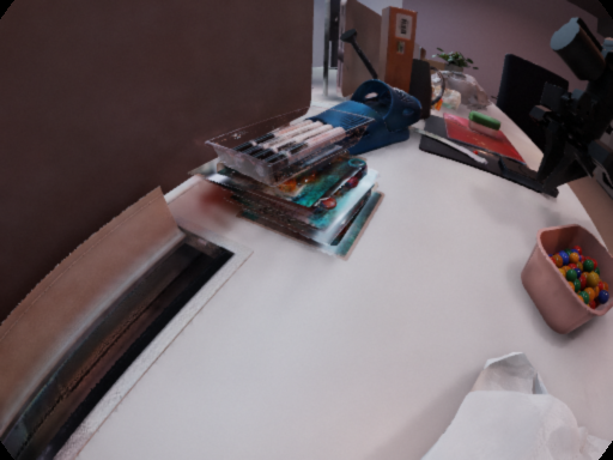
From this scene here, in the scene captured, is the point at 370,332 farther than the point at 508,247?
No

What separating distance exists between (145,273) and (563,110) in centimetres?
50.5

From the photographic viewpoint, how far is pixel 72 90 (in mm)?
134

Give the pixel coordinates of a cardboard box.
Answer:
(402,38)

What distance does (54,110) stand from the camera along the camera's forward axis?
4.98 inches

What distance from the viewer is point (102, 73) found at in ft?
0.505

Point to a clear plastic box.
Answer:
(303, 163)

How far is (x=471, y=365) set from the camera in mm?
150

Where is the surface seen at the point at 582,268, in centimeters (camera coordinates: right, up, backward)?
(32.6, -4.6, -17.3)

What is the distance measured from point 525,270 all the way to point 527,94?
163.1 cm

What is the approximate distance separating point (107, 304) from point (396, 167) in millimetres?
433

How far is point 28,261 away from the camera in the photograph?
0.449 feet

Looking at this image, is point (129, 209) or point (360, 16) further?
point (360, 16)

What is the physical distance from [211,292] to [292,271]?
0.075 m

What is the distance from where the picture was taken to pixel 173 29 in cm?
19.5

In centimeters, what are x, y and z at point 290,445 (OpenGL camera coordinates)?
(-1.0, -13.2, -11.8)

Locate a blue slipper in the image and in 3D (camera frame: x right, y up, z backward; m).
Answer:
(396, 115), at (0.168, 0.213, -0.424)

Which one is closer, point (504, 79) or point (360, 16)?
point (360, 16)

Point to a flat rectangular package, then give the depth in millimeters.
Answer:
(311, 193), 239 millimeters

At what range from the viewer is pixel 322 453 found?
114 millimetres

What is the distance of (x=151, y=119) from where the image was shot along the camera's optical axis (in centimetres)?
22.9
